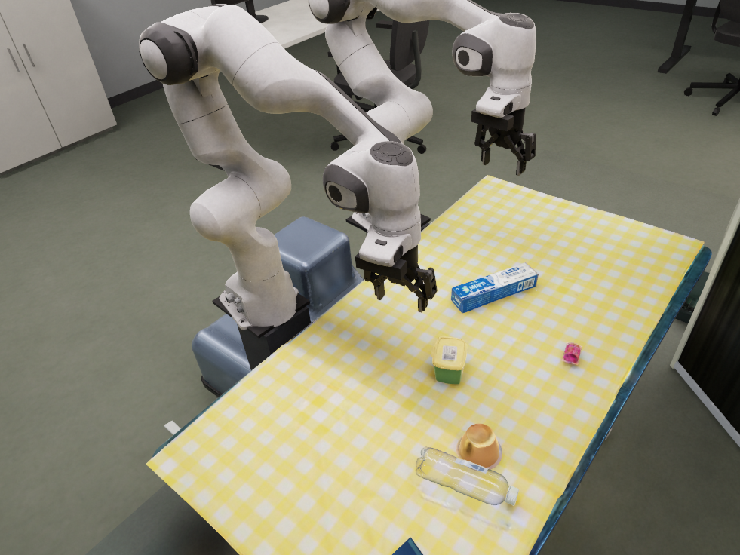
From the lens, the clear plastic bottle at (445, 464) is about 3 feet away.
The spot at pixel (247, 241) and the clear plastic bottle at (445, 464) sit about 2 feet from each other.
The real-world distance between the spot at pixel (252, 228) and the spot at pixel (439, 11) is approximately 2 feet.
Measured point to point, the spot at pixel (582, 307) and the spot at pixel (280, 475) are 3 feet apart.
